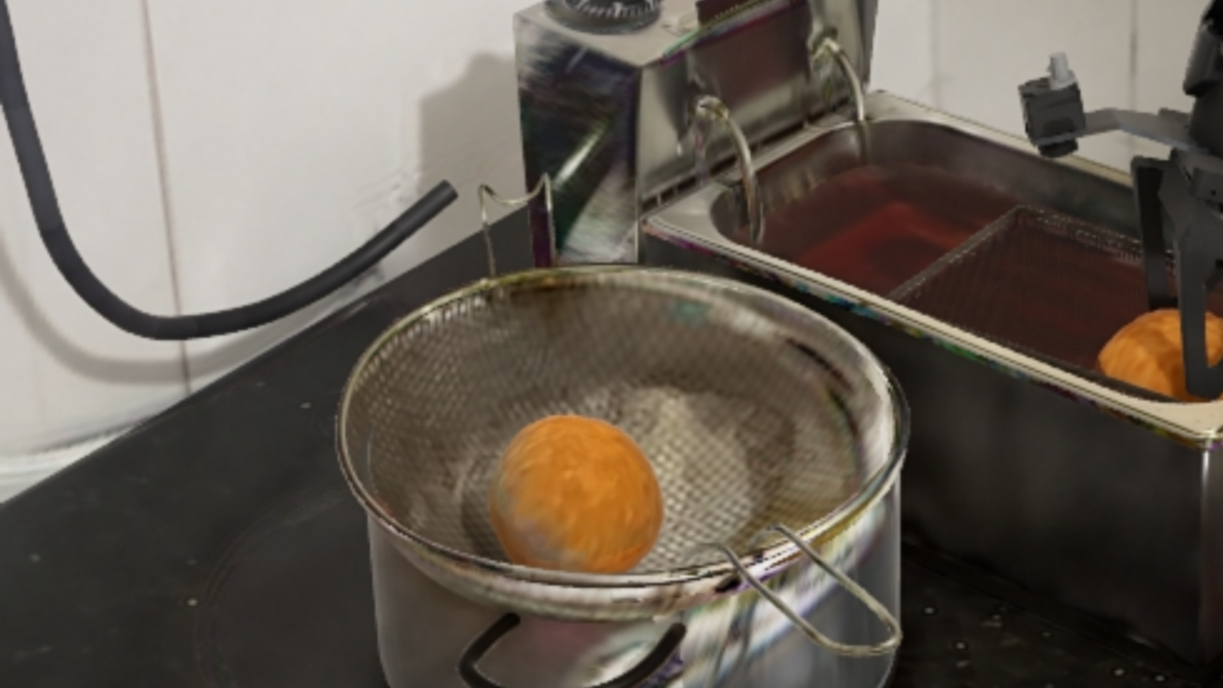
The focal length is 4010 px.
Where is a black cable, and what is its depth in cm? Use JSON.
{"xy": [251, 313], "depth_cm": 195.9}
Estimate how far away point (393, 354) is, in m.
1.80
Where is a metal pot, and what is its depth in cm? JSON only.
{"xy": [458, 684], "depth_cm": 171.6}
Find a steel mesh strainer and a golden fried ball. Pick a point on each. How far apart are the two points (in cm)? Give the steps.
Steel mesh strainer: pixel (776, 374), depth ~ 184.5 cm
Golden fried ball: pixel (583, 471), depth ~ 172.4 cm
Gap across the image ~ 9.2 cm
Depth gap = 184.5 - 172.4 = 12.1 cm
Distance = sqrt(gap across the image**2 + depth gap**2) = sqrt(9.2**2 + 12.1**2) = 15.2 cm
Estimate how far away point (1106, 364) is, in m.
1.81
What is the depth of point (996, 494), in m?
1.82
